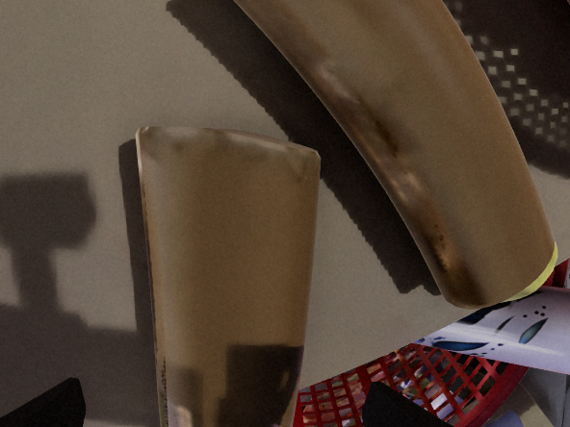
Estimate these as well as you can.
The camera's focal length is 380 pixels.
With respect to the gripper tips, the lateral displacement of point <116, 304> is 5.3cm left.
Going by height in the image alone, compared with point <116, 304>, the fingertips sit lower.
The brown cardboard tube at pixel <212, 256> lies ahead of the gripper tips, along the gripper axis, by 2.5cm.
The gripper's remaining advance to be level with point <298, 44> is 3.5cm.
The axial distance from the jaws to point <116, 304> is 7.0cm.
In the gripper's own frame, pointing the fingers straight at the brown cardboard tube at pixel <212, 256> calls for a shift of 0.4cm left and 3.6cm up.
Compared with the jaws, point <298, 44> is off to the right.
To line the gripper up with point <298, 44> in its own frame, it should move 2.2cm right and 10.1cm up.
